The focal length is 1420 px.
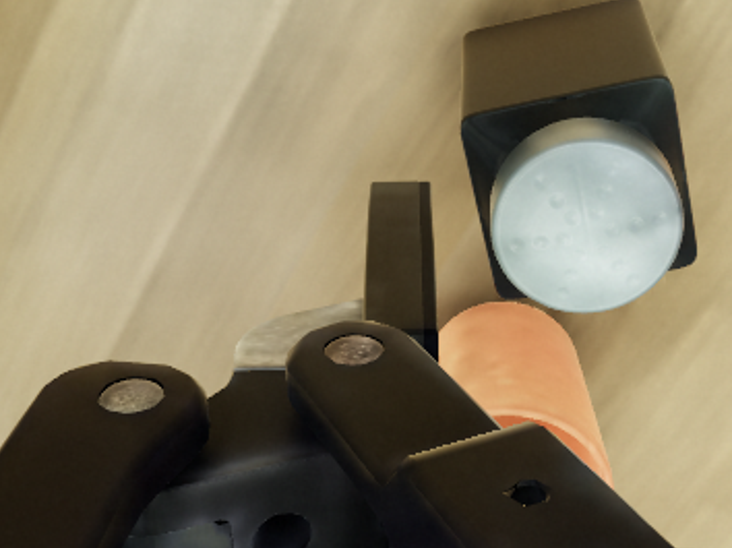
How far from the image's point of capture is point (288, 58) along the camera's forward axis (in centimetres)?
28.5

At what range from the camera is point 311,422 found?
11.7cm

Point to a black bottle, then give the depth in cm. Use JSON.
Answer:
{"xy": [586, 77], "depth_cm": 23.8}

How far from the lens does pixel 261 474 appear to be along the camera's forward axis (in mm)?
117

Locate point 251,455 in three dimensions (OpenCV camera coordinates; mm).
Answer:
(-10, 15, 118)

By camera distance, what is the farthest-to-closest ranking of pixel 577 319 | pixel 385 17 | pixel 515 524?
pixel 577 319, pixel 385 17, pixel 515 524

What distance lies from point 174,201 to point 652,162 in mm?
117

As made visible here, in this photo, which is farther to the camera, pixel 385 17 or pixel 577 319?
pixel 577 319

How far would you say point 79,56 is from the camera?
0.29 metres

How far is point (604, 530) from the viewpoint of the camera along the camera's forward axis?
91 mm

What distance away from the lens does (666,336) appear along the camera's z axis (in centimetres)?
30.7

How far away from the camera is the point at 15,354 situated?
32.0cm

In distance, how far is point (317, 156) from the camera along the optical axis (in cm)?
29.4

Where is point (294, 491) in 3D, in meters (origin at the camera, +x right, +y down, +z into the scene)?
(-0.006, 0.018, 0.118)

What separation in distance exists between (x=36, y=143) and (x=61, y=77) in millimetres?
16

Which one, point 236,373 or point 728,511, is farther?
point 728,511

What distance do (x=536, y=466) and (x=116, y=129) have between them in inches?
8.32

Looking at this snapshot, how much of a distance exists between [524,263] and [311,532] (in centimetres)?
11.4
